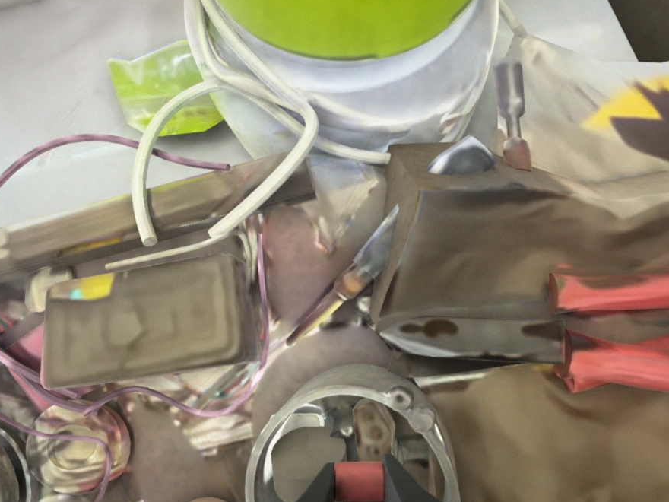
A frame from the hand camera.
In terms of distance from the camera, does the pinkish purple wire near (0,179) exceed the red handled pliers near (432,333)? yes
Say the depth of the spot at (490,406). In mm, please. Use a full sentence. Measured from the camera, the spot at (490,406) is 174 mm away.
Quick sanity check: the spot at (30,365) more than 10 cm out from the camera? yes
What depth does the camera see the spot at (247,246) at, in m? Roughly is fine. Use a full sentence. From where the picture was taken, the spot at (247,246) is about 0.19 m away.
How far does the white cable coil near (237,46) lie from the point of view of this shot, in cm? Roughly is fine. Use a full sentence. The distance from the camera to the white cable coil near (237,46) is 19 cm.
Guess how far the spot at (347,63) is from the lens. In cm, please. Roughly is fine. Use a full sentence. Measured from the camera, the spot at (347,63) is 20 cm away.
